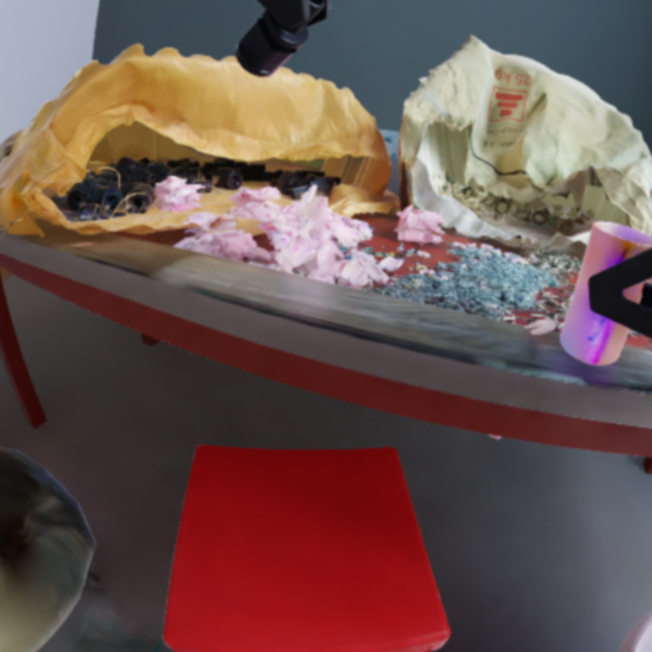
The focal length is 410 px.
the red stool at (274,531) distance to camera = 15.2 inches
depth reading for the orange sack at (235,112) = 16.6 inches
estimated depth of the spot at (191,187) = 15.4 inches
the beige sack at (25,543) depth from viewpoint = 13.3 inches
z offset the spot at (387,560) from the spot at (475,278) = 3.3 inches
